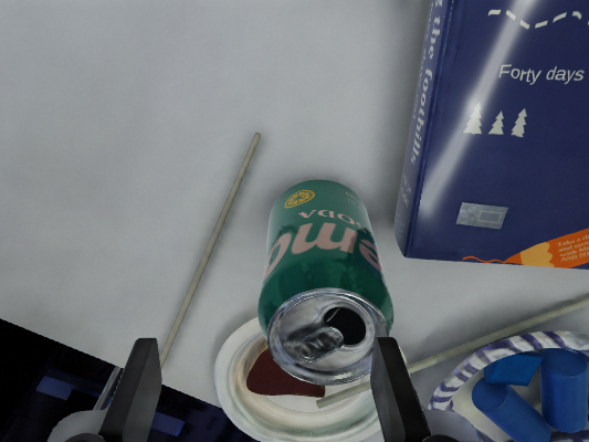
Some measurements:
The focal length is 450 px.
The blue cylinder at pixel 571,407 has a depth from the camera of 33.8 cm.
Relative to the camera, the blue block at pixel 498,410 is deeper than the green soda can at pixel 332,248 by 13.3 cm.
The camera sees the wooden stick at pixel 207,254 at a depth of 31.5 cm.
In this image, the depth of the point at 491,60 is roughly 22.1 cm.
